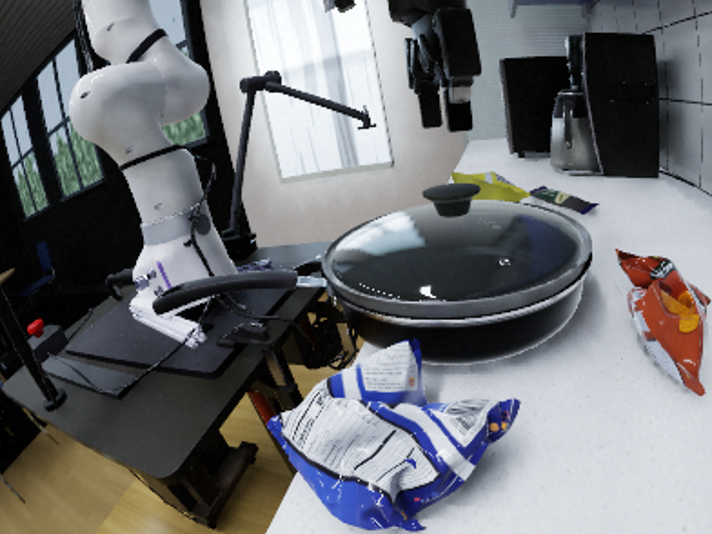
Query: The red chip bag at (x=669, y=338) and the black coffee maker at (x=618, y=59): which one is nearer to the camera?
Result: the red chip bag
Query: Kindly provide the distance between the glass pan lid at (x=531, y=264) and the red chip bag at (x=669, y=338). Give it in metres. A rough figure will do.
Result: about 0.13 metres
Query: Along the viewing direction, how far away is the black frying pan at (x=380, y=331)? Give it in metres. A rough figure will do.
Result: about 0.32 metres
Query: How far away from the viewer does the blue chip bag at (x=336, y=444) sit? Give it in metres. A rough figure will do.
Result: about 0.21 metres
